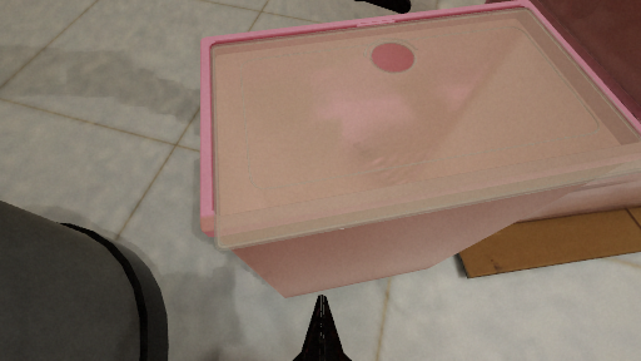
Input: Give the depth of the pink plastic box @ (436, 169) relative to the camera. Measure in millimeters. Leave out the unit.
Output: 119
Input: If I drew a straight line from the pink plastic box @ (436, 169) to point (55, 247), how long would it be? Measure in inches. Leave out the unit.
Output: 10.7
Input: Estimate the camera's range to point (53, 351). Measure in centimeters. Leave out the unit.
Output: 17.1
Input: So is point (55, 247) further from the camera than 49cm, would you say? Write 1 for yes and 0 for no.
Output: 0
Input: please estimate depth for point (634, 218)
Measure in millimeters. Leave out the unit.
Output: 413
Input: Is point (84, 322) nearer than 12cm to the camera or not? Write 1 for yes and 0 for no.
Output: 0
